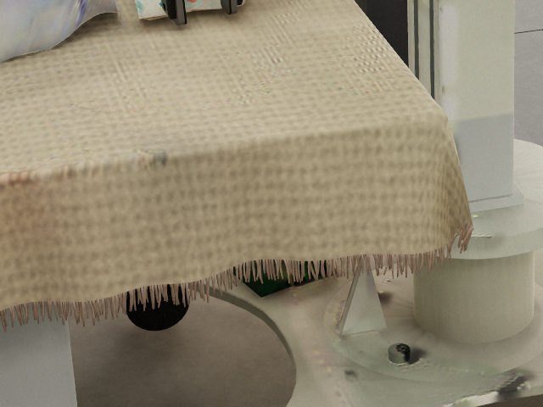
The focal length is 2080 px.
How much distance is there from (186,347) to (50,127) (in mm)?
1034

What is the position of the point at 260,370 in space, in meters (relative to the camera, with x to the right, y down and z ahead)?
(-0.013, 0.197, 2.440)

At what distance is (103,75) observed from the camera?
1.560 metres

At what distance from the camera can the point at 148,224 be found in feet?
4.775

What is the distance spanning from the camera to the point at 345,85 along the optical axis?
1.524 m

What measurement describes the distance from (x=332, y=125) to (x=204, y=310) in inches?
44.17

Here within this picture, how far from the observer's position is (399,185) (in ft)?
4.859

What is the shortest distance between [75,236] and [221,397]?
0.974m

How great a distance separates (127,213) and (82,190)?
0.037 m

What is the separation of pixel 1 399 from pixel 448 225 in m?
0.385

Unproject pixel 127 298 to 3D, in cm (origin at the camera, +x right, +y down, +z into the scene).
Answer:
(-17.3, 11.4, 249.7)

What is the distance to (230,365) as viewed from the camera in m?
2.453

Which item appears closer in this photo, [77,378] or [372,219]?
[372,219]

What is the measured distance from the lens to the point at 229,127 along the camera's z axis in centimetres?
147.2

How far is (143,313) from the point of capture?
2.510 metres

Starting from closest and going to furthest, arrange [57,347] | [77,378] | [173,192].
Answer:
1. [173,192]
2. [57,347]
3. [77,378]

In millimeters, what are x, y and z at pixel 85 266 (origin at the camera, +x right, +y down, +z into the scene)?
(-130, 44, 1453)

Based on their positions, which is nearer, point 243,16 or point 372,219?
point 372,219

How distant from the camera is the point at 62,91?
1.540m

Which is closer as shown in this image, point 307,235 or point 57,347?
point 307,235

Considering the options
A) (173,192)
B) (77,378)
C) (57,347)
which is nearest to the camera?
(173,192)

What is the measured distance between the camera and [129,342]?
250.9cm

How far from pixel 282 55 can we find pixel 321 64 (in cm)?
3.6
